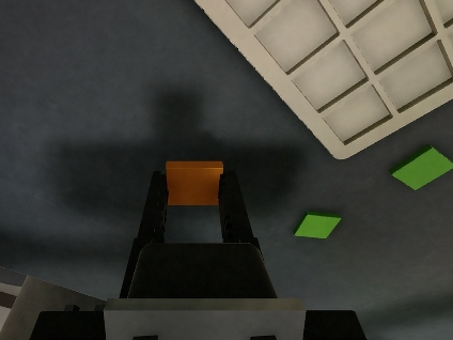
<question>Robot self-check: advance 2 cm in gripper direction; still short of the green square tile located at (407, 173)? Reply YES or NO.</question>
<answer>YES</answer>
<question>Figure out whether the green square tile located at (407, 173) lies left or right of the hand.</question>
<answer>right</answer>
